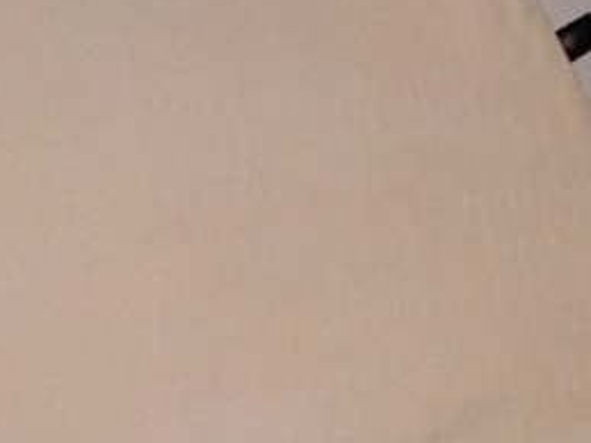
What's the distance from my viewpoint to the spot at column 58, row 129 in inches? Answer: 12.8 inches
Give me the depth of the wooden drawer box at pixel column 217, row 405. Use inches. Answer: 11.8 inches
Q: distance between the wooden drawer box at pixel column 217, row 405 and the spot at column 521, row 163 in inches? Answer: 2.9 inches
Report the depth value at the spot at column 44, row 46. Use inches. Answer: 13.1 inches
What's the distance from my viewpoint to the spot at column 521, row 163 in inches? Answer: 12.7 inches
